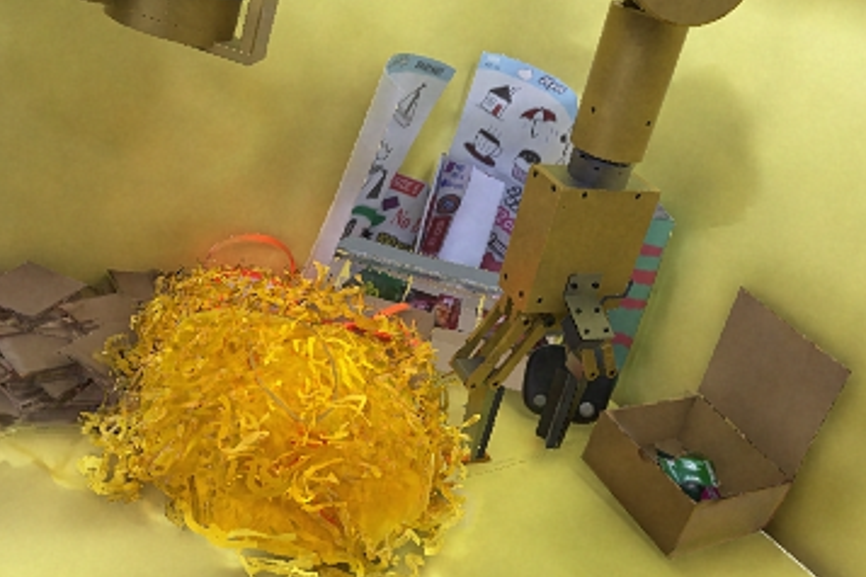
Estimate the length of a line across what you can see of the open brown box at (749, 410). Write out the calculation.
Real span: about 18.6 cm
Opposite edges: (631, 516), (819, 348)
Apparent span = sqrt((819 - 631)^2 + (516 - 348)^2) = 252 px
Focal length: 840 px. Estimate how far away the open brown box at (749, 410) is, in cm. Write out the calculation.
Depth = focal length * real span / apparent span = 840 * 18.6 / 252 = 62.0 cm
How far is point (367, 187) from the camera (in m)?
0.79
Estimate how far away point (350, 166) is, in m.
0.69
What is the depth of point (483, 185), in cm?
80.4
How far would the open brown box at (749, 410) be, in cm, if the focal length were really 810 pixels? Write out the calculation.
Depth = focal length * real span / apparent span = 810 * 18.6 / 252 = 59.8 cm
